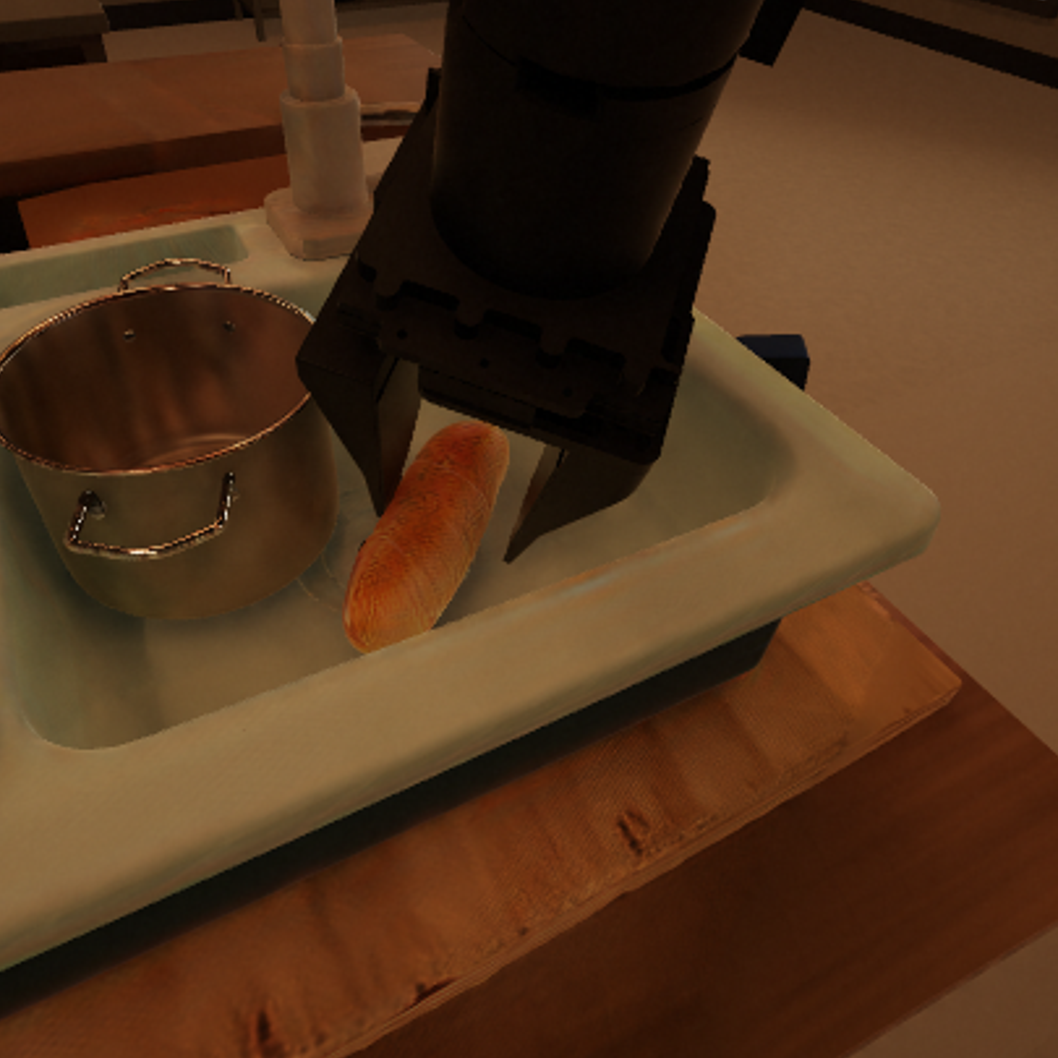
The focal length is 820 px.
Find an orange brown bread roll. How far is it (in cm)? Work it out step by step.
Location: (448, 531)
Opposite edges: (384, 512), (469, 563)
Span in the image = √((469 − 384)² + (563 − 512)²) = 99 px
Physical span ≈ 3.1 cm
Depth = focal length × physical span / span in the image = 820 × 3.1 / 99 = 25.7 cm
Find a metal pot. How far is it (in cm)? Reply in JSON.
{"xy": [207, 476], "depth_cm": 21.6}
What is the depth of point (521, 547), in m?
0.25
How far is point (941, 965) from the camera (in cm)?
21.9
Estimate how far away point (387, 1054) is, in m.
0.20
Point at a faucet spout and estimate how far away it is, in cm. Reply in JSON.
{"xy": [340, 181], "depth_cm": 31.3}
